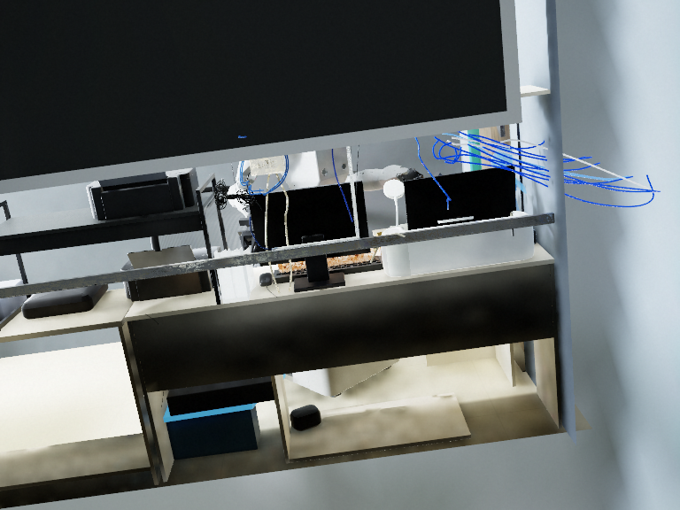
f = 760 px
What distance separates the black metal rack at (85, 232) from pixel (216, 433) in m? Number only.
1.04
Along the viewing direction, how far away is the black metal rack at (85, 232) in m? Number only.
2.85
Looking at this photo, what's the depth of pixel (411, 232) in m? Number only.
2.84
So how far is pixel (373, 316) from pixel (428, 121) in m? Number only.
0.81
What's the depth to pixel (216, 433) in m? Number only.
3.27
